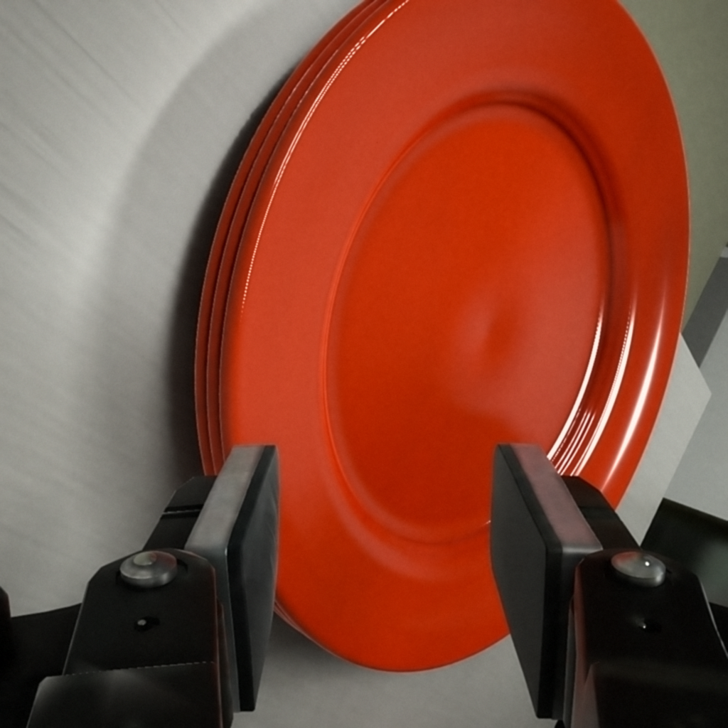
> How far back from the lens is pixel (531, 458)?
4 inches
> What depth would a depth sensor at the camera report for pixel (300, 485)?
10 inches
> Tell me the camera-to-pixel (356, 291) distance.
10 inches
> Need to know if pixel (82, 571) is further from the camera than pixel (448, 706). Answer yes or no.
No
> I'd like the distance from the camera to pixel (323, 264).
9 inches
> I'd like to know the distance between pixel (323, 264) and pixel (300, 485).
3 inches
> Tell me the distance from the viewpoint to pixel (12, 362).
8 inches
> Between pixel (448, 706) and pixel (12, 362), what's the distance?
11 inches
